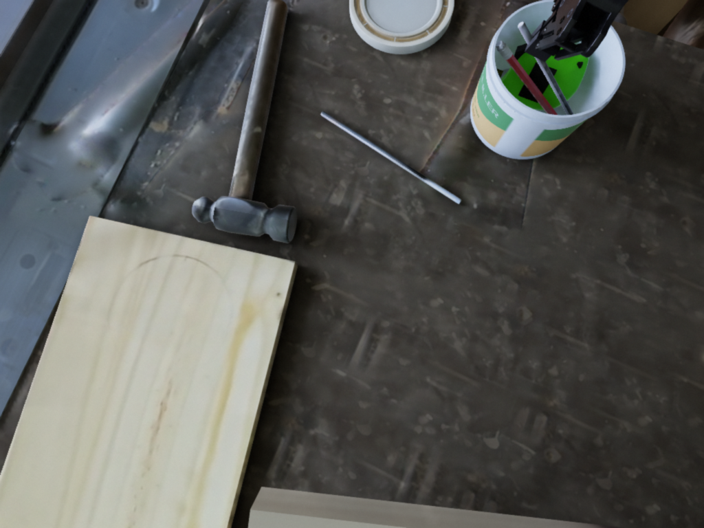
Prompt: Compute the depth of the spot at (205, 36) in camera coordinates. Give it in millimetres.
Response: 469 millimetres

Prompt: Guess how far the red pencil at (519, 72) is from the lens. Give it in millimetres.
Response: 378 millimetres

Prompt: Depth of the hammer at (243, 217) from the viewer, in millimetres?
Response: 397 millimetres

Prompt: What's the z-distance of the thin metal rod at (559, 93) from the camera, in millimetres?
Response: 360 millimetres

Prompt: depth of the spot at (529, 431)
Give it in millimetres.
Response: 389 millimetres

